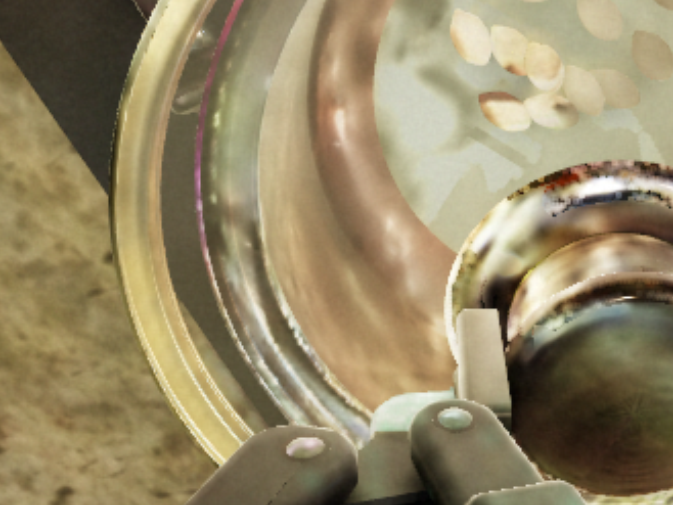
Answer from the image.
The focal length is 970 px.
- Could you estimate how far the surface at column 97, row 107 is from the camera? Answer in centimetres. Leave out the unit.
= 36.0
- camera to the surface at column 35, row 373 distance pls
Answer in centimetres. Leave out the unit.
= 42.1
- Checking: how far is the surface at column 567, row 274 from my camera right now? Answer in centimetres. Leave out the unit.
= 15.6
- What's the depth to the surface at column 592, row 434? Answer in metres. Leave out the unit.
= 0.152
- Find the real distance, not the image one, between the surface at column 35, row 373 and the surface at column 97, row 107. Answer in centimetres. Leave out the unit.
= 12.5
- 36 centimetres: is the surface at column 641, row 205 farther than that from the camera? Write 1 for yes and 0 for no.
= 0
